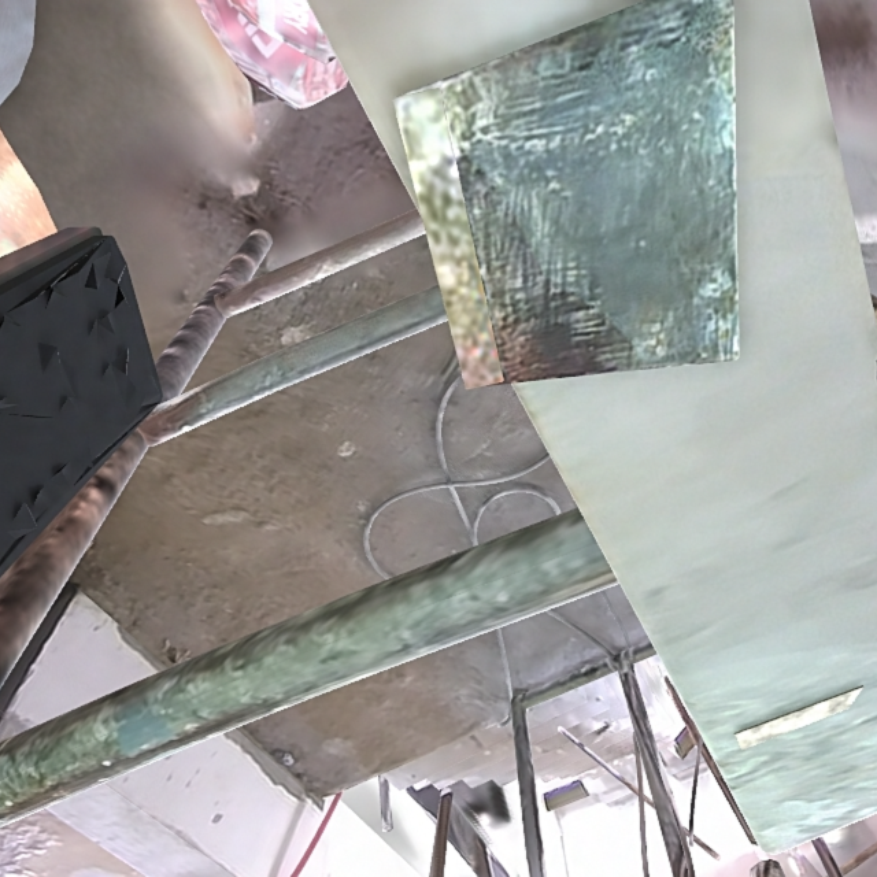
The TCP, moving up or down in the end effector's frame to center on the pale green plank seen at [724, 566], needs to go 0.15 meters down.
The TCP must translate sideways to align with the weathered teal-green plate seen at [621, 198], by 0.03 meters right.
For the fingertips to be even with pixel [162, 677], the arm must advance 0.17 meters.
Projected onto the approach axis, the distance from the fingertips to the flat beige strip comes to 0.13 meters.
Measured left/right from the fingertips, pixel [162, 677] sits 0.18 meters left.
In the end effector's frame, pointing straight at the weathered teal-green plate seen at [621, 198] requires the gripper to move down.
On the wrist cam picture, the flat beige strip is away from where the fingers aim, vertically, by 0.24 meters down.
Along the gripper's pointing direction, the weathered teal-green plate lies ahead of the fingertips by 0.12 meters.
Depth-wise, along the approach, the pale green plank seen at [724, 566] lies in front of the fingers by 0.12 meters.
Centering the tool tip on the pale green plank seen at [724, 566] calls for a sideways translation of 0.08 meters right.
